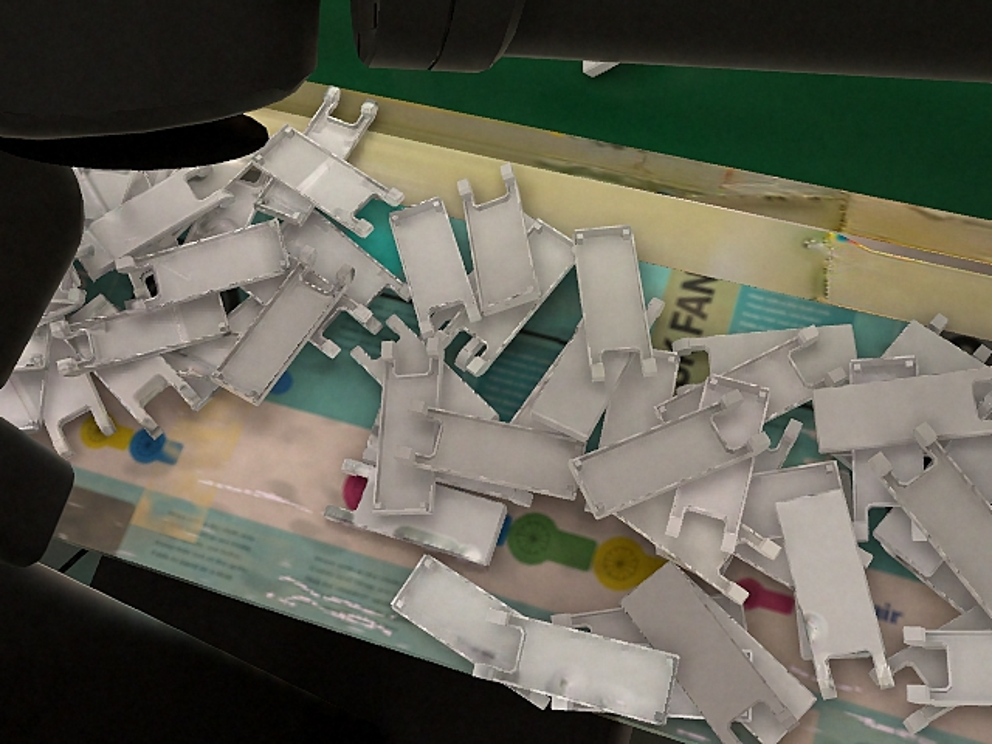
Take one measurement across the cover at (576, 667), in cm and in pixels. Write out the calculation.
True span: about 3.7 cm
Edges: (568, 700), (585, 632)
Span in pixels = sqrt((585 - 568)^2 + (700 - 632)^2) = 70 px
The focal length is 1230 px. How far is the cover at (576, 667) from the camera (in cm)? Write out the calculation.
Depth = focal length * true span / span in pixels = 1230 * 3.7 / 70 = 65.0 cm
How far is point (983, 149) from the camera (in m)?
0.801
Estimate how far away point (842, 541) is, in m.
0.663
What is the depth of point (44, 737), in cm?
58.6
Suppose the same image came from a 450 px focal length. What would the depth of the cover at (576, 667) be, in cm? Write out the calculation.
Depth = focal length * true span / span in pixels = 450 * 3.7 / 70 = 23.8 cm
